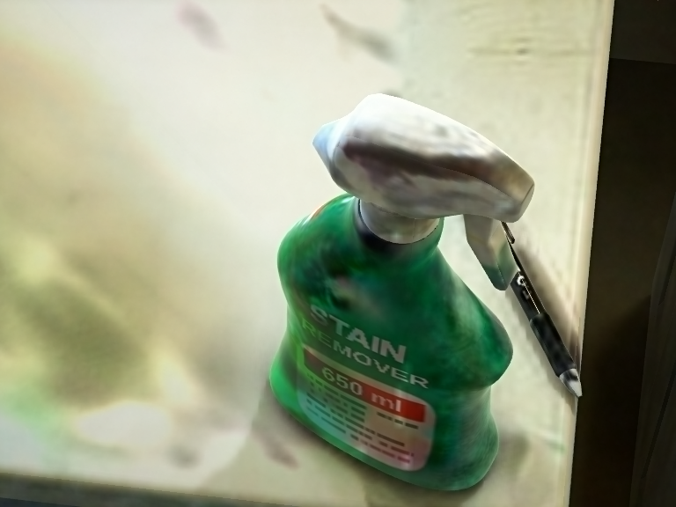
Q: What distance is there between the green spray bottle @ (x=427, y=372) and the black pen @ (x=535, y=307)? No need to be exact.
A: 15 cm
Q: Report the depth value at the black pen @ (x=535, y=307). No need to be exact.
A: 115 cm
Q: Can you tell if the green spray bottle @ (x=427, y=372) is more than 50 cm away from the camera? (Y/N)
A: Y
